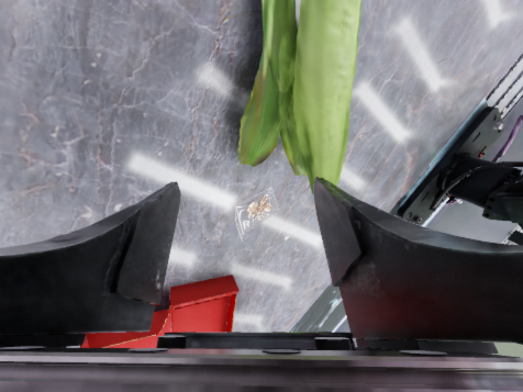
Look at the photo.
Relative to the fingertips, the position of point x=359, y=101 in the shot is higher.
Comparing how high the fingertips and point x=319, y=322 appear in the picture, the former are higher.
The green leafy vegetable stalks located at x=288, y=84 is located 9.2 cm from the end effector's fingertips.
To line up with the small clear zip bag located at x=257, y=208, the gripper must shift right.
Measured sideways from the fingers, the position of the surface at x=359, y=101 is 12.7 cm right.
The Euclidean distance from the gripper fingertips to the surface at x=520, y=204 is 33.0 cm.
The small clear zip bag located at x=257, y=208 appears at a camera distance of 25.2 cm.
